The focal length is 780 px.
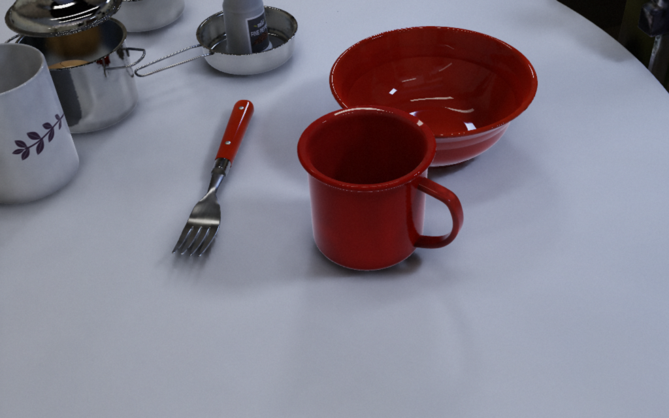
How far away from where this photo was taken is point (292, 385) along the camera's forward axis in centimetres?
47.0

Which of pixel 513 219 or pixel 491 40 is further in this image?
pixel 491 40

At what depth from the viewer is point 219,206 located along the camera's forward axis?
1.937 feet

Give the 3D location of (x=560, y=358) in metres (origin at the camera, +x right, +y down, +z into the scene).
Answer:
(0.138, 0.091, 0.476)

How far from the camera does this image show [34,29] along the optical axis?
24.24 inches

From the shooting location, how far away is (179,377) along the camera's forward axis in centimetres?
47.8

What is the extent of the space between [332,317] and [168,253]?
0.14 metres

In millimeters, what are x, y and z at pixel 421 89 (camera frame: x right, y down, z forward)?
(76, -105, 687)

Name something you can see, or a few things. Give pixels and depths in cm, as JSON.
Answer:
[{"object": "frying pan", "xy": [282, 46], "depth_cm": 73.2}, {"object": "fork", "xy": [228, 145], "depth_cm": 63.5}, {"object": "red mug", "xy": [383, 224], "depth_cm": 50.6}]

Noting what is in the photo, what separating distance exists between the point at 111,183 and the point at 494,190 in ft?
0.99

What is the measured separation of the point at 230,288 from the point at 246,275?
0.049 ft

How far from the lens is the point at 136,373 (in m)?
0.48

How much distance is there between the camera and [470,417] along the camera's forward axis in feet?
1.47

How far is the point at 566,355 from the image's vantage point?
477 millimetres

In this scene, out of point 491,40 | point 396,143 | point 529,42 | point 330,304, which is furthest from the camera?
point 529,42

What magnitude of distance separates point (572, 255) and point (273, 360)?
0.22 meters

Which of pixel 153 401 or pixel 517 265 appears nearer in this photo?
pixel 153 401

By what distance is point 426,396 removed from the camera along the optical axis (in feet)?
1.51
